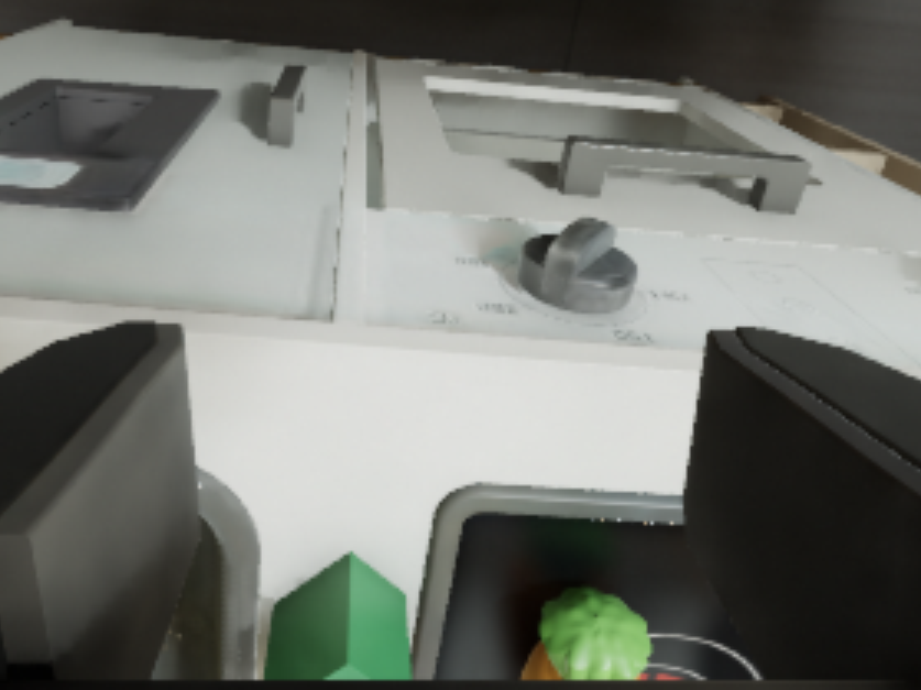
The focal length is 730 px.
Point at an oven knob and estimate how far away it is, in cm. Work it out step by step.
Position in the image: (579, 278)
Edge pixels: (519, 265), (637, 265)
Size in pixels = 637 - 519 = 118 px
True size ≈ 4.1 cm
Depth = focal length × true size / size in pixels = 730 × 4.1 / 118 = 25.4 cm
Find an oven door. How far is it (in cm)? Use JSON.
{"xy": [767, 186], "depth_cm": 35.5}
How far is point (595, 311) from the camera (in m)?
0.243
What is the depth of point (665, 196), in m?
0.369
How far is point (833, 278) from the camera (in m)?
0.292
